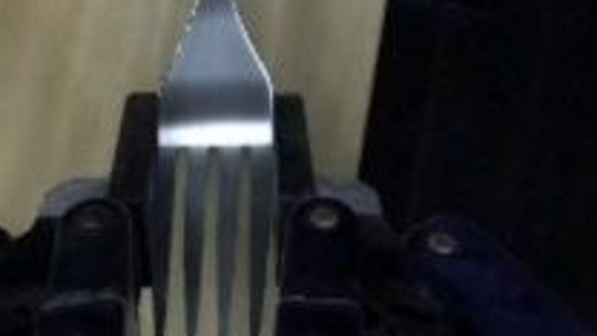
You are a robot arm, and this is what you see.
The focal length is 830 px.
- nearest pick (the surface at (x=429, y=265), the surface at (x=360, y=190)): the surface at (x=429, y=265)
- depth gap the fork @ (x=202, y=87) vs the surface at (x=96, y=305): 57mm
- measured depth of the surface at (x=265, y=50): 206mm
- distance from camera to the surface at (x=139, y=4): 201mm
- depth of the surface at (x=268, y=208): 166mm
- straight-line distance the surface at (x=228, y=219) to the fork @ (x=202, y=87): 29mm
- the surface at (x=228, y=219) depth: 164mm
